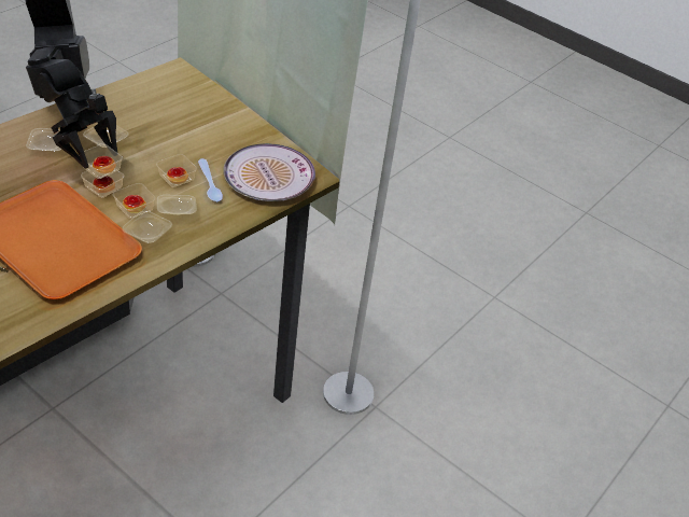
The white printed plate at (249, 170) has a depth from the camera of 1.9 meters.
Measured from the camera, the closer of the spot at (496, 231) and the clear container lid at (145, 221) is the clear container lid at (145, 221).
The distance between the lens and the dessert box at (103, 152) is 1.8 meters.
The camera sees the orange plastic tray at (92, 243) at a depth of 1.7 meters.
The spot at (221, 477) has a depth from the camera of 2.2 meters.
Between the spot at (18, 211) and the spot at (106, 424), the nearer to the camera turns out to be the spot at (18, 211).
